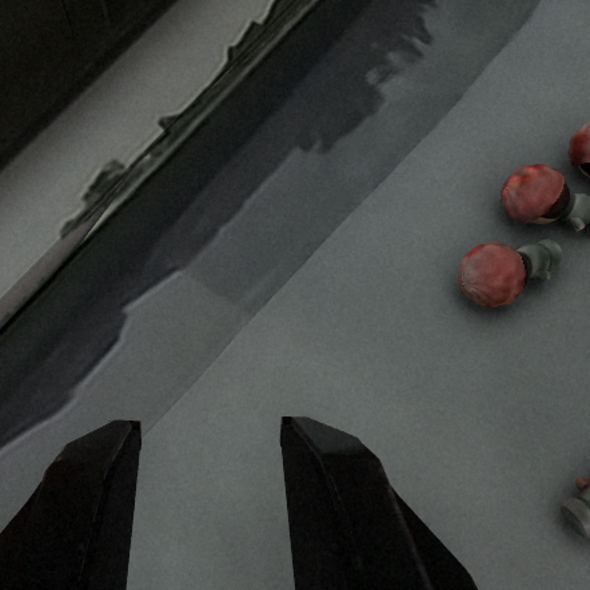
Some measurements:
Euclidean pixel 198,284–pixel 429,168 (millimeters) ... 92
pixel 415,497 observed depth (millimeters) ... 175
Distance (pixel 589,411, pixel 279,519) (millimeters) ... 92
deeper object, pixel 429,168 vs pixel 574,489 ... pixel 429,168
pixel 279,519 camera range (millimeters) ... 170
